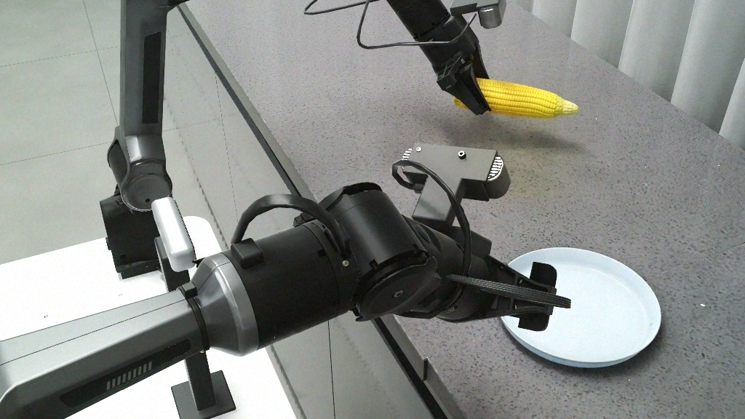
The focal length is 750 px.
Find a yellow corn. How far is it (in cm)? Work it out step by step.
Position in the image: (516, 95)
Edges: (483, 95), (579, 109)
Span in the image = sqrt((579 - 483)**2 + (109 - 95)**2) = 97 px
True span ~ 12.7 cm
Distance from the camera = focal length * true span / span in the image = 750 * 12.7 / 97 = 98.2 cm
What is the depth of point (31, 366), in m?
0.346
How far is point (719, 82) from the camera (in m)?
1.097
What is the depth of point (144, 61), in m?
0.853
